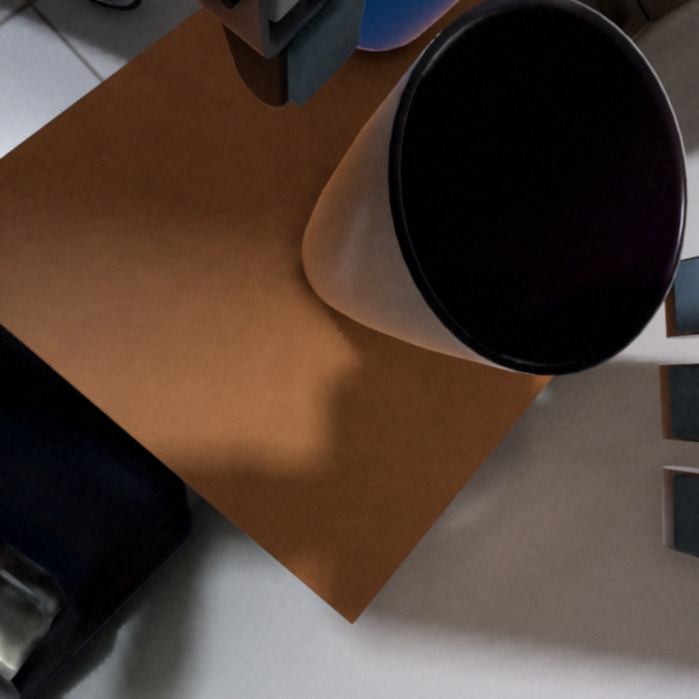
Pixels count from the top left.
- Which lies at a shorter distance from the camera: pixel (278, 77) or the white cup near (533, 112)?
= pixel (278, 77)
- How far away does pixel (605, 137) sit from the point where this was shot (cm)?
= 15
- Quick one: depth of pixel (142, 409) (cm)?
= 21
